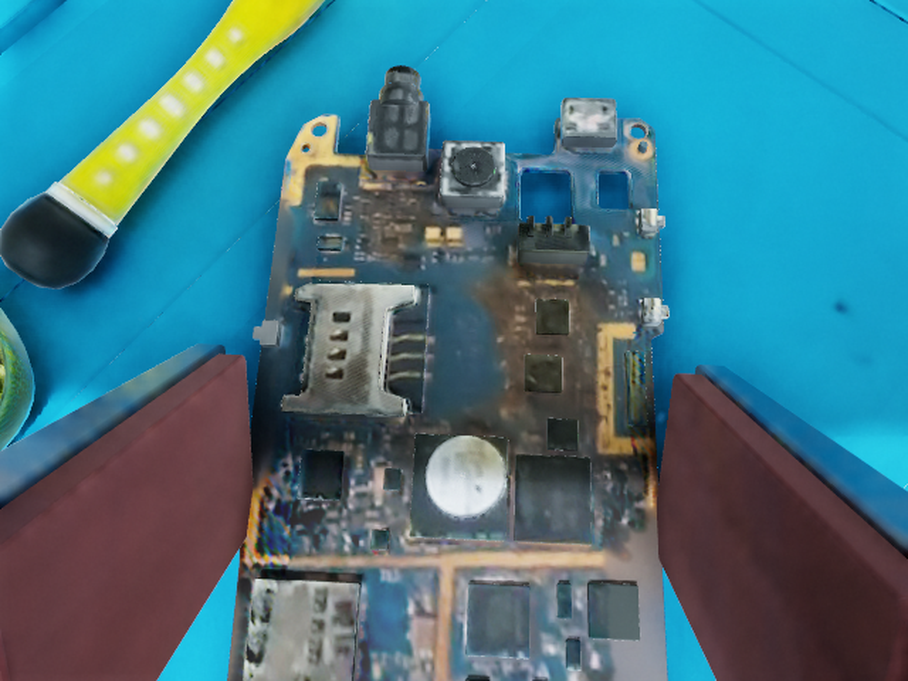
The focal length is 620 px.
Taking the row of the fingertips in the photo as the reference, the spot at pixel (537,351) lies above it.
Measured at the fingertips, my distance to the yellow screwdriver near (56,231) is 0.064 m.
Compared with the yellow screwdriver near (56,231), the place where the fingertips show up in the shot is lower.
